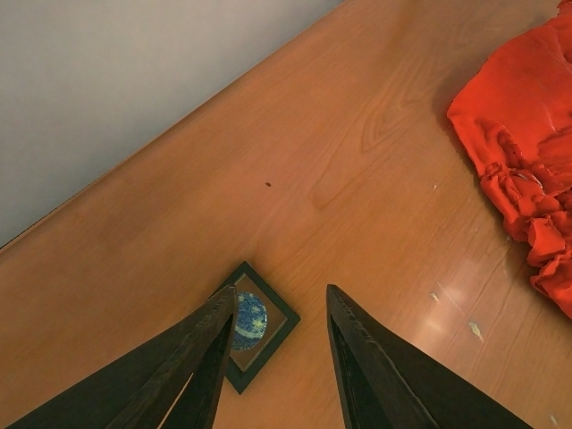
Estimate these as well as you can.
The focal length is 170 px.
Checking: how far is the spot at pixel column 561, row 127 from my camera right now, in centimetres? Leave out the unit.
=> 20.8
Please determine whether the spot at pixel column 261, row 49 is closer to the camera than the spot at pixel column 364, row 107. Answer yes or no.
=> No.
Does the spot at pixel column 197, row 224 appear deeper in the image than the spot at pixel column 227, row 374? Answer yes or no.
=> Yes.
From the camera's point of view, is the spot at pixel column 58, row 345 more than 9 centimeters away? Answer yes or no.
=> Yes.
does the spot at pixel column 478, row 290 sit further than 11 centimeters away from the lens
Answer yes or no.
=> Yes.
